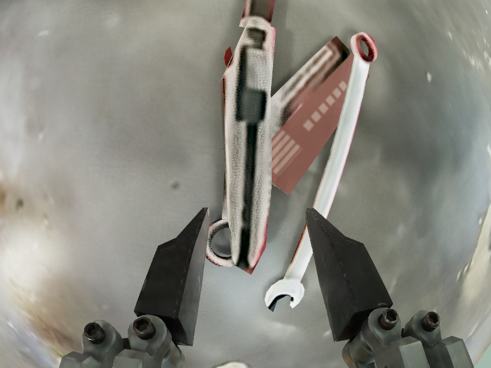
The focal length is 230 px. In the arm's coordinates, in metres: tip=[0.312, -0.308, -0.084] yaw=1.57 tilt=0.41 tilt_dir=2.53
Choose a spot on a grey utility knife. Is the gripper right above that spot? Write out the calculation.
Grey utility knife: pixel (257, 43)
Where the gripper would land: (250, 203)
Offset right in the picture ≈ 0.004 m
Offset up in the picture ≈ 0.084 m
Picture right, in the arm's axes = (cos(yaw), sin(yaw)) = (cos(1.57), sin(1.57)) = (0.001, 1.000)
Picture up, in the arm's axes = (-sin(yaw), cos(yaw)) = (-1.000, 0.001)
Move = offset right × picture right + offset up × picture up = 0.004 × (0.001, 1.000) + 0.084 × (-1.000, 0.001) = (-0.084, 0.004) m
Target = tip + move = (0.312, -0.308) + (-0.084, 0.004) = (0.228, -0.304) m
Distance to move = √((-0.084)² + 0.004²) = 0.084 m
Lined up (within 0.02 m)? 0.084 ≥ 0.02, so no
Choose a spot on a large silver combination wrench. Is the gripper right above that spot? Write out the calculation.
Large silver combination wrench: pixel (344, 137)
Where the gripper would land: (250, 203)
Offset right in the picture ≈ 0.068 m
Offset up in the picture ≈ 0.036 m
Picture right, in the arm's axes = (cos(yaw), sin(yaw)) = (cos(1.57), sin(1.57)) = (0.001, 1.000)
Picture up, in the arm's axes = (-sin(yaw), cos(yaw)) = (-1.000, 0.001)
Move = offset right × picture right + offset up × picture up = 0.068 × (0.001, 1.000) + 0.036 × (-1.000, 0.001) = (-0.036, 0.068) m
Target = tip + move = (0.312, -0.308) + (-0.036, 0.068) = (0.276, -0.240) m
Distance to move = √((-0.036)² + 0.068²) = 0.077 m
Lined up (within 0.02 m)? 0.077 ≥ 0.02, so no
